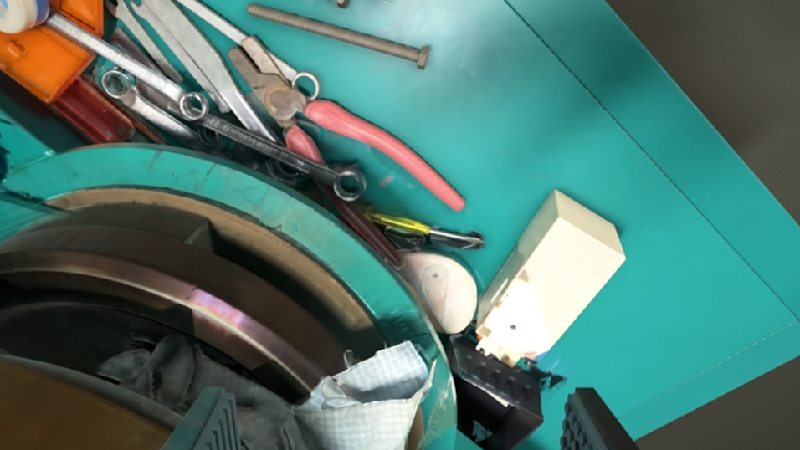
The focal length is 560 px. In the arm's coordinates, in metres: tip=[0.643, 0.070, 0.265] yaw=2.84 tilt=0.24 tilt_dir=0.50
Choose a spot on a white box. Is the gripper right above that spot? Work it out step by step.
White box: pixel (527, 299)
Going straight down, the gripper lands at: (471, 95)
Offset right in the image ≈ 0.063 m
Offset up in the image ≈ -0.154 m
Image right, in the arm's axes = (cos(yaw), sin(yaw)) = (cos(2.84), sin(2.84)) = (-0.955, 0.297)
Image up, in the arm's axes = (-sin(yaw), cos(yaw)) = (-0.297, -0.955)
Move = offset right × image right + offset up × image up = 0.063 × (-0.955, 0.297) + (-0.154) × (-0.297, -0.955) = (-0.014, 0.166) m
New position = tip + move = (0.643, 0.070) + (-0.014, 0.166) = (0.629, 0.236) m
Distance to move = √((-0.014)² + 0.166²) = 0.167 m
Lined up (within 0.02 m)? 0.167 ≥ 0.02, so no
